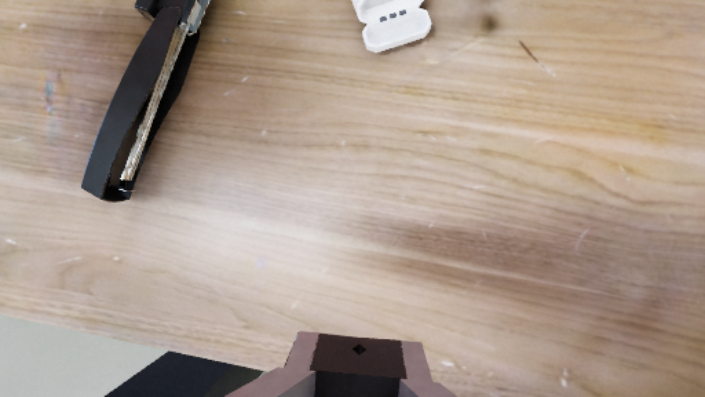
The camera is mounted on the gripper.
The horizontal offset in the image from the tool tip to the spot at (70, 266) is 10 inches left.
The separation between the fingertips and the spot at (72, 93) measures 13 inches.
The gripper is lined up with the spot at (33, 137) once it moves 11 inches left and 2 inches up.
To be level with the spot at (33, 137), the gripper must still advance 8 inches.
